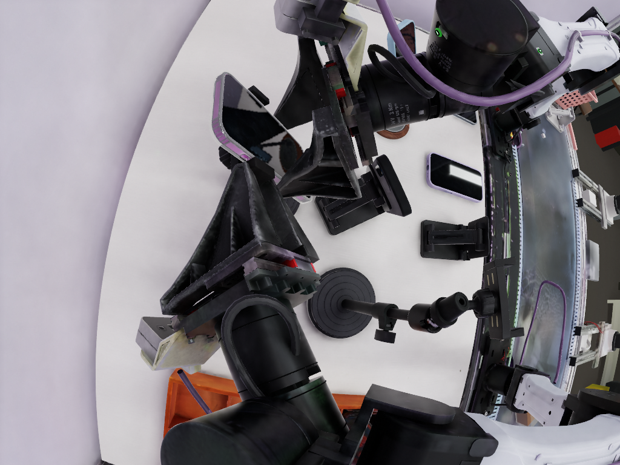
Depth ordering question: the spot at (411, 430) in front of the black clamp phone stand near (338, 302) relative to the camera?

Yes

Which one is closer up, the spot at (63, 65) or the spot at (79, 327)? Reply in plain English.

Checking the spot at (63, 65) against the spot at (79, 327), the one with less depth is the spot at (63, 65).

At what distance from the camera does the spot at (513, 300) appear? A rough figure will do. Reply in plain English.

The distance from the camera to the spot at (513, 300) is 53 cm.

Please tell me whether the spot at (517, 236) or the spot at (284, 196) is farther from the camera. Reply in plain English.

Of the spot at (517, 236) and the spot at (284, 196), the more remote from the camera is the spot at (517, 236).

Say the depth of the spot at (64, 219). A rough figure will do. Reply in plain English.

The depth of the spot at (64, 219) is 28 cm.

